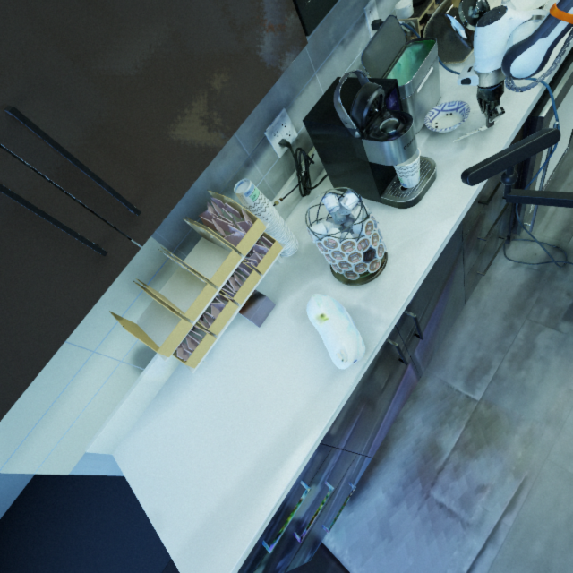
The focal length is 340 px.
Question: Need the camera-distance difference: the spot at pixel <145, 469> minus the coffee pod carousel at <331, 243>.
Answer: Around 21.1 cm.

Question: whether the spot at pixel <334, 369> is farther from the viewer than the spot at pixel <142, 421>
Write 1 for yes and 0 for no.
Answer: 0

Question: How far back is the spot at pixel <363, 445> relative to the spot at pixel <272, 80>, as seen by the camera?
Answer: Around 63.3 cm.

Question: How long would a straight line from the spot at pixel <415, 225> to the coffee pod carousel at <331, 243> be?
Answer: Around 37.0 cm.

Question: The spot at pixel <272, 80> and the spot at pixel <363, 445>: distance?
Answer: Around 128.4 cm.

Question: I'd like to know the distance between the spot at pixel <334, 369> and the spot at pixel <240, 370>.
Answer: Around 33.2 cm.

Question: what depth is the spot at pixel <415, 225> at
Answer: Around 111.9 cm.

